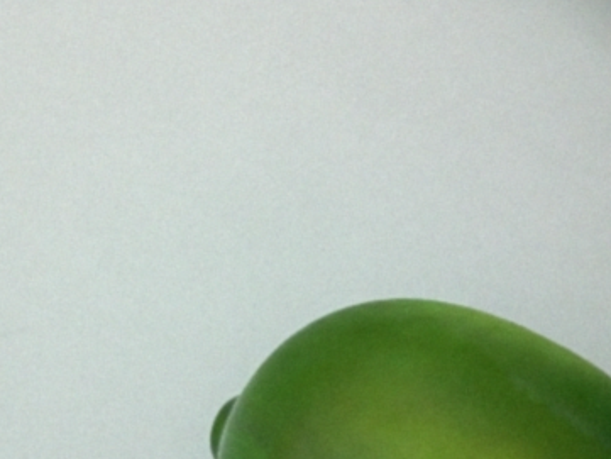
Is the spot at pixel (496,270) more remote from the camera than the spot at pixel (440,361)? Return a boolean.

true

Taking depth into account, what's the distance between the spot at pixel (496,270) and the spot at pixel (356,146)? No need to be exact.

about 5 cm

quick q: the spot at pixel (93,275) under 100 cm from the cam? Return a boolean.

true

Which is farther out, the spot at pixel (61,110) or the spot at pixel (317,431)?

the spot at pixel (61,110)

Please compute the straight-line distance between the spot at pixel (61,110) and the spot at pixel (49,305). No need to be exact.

about 6 cm

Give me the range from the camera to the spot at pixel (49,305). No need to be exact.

about 48 cm

